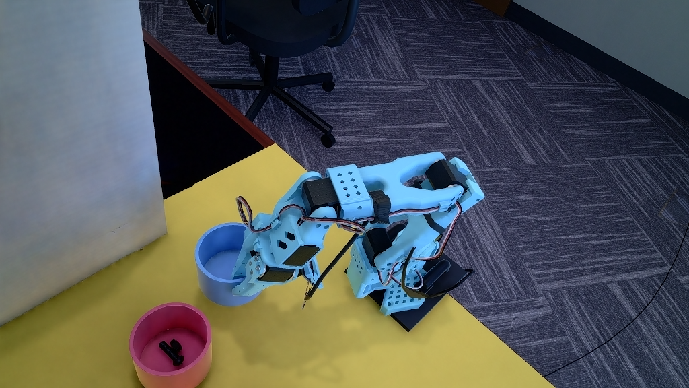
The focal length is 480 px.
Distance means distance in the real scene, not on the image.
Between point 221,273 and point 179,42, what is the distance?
190.3 cm

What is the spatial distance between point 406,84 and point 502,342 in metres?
1.838

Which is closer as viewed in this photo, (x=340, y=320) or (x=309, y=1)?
(x=340, y=320)

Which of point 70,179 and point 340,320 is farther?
point 340,320

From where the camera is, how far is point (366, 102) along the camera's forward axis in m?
2.167

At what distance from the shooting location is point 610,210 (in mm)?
1991

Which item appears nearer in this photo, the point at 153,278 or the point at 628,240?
the point at 153,278

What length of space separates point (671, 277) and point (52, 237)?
2.027m

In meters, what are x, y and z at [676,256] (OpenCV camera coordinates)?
(1.295, 0.243, 1.878)

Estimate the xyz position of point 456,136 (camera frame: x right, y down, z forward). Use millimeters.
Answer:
(495, -254, 2125)

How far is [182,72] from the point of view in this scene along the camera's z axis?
0.880 metres

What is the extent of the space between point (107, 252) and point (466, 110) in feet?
6.419

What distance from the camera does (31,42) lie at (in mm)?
355

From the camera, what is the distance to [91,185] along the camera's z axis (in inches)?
19.31

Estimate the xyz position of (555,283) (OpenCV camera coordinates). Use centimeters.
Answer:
(73.5, 31.3, 167.6)

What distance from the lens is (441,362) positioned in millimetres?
599

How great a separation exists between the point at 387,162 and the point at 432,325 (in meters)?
1.334

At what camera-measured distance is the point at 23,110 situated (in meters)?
0.385

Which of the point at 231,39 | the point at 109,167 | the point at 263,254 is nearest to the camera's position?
the point at 263,254

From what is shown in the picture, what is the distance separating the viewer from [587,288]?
169.0 cm

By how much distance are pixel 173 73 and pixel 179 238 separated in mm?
372

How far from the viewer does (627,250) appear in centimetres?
185.4

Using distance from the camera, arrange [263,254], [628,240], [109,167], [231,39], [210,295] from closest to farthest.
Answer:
[263,254], [109,167], [210,295], [231,39], [628,240]
